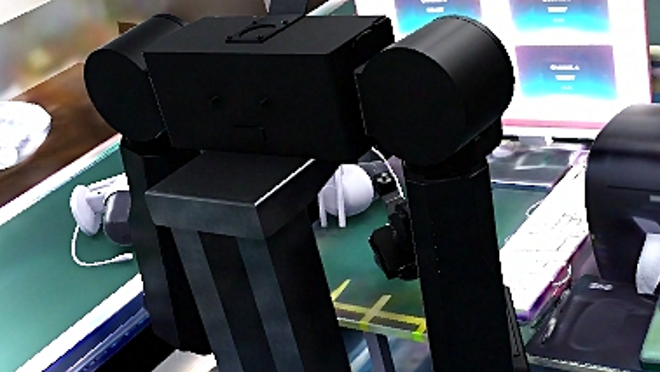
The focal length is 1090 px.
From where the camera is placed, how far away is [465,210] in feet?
3.512

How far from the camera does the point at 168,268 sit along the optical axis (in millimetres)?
1417

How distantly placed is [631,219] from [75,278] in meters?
0.834

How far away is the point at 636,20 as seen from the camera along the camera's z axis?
5.413ft

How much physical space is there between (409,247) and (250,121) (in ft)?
1.302

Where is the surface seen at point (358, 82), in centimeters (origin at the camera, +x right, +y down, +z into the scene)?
(2.8, -10.0, 106.2)

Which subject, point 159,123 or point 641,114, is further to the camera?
point 641,114

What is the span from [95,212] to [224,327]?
2.240 ft

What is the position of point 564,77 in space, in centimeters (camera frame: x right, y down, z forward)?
(38.1, -17.6, 175.9)

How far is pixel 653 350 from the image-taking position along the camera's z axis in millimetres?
1341

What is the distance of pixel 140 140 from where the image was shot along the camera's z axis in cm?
130.9

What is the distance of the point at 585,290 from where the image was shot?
4.992 feet

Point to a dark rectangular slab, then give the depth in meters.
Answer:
[535, 165], 1.896 meters

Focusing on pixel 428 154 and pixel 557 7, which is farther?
pixel 557 7

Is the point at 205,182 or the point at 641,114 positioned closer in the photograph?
the point at 205,182

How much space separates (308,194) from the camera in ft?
3.688

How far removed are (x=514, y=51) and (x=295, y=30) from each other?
73.8cm

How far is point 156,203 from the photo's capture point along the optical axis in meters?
1.151
